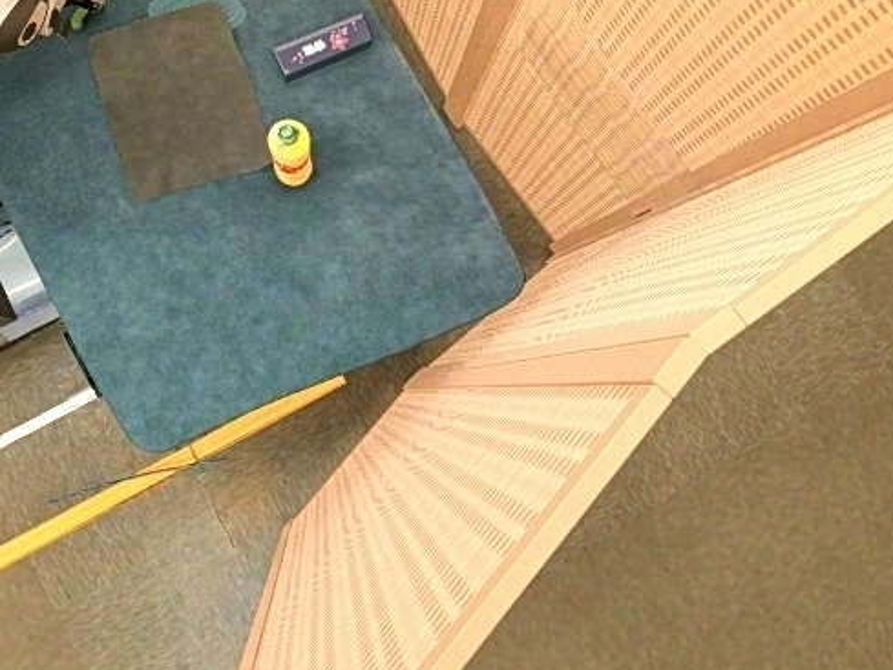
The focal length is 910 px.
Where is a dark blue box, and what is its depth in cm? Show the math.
Pixel: (346, 39)
Endpoints: (277, 66), (370, 29)
Size in pixels = √((370 - 277)² + (66 - 29)²) = 100 px
True size ≈ 16.7 cm
Depth = focal length × true size / size in pixels = 910 × 16.7 / 100 = 152.0 cm
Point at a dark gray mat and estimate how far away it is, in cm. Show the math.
Pixel: (176, 101)
Endpoints: (155, 16), (204, 184)
Size in pixels = √((204 - 155)² + (184 - 16)²) = 175 px
True size ≈ 29.5 cm
Depth = focal length × true size / size in pixels = 910 × 29.5 / 175 = 153.4 cm
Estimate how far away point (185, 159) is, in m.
1.518
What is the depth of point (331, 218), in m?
1.522
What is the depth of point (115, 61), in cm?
153.1
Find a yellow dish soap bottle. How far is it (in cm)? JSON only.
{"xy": [291, 157], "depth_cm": 133.9}
